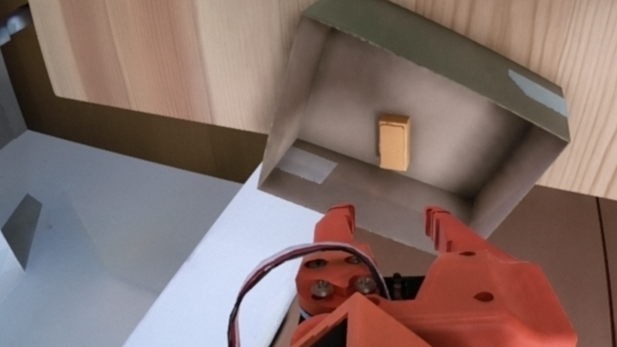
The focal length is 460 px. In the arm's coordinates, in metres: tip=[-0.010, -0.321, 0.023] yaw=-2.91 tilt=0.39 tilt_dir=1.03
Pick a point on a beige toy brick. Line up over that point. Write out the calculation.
Beige toy brick: at (391, 133)
Where the gripper would land: (424, 115)
Gap right in the picture ≈ -0.015 m
Gap up in the picture ≈ -0.007 m
Picture right, in the arm's axes = (cos(yaw), sin(yaw)) = (cos(-2.91), sin(-2.91)) = (-0.973, -0.230)
Picture up, in the arm's axes = (-sin(yaw), cos(yaw)) = (0.230, -0.973)
Move = gap right × picture right + gap up × picture up = -0.015 × (-0.973, -0.230) + (-0.007) × (0.230, -0.973) = (0.013, 0.010) m
Goal = tip + move = (-0.010, -0.321) + (0.013, 0.010) = (0.003, -0.311) m
Distance to move = √(0.013² + 0.010²) = 0.016 m
Lined up already (within 0.02 m)? 0.016 < 0.02, so yes
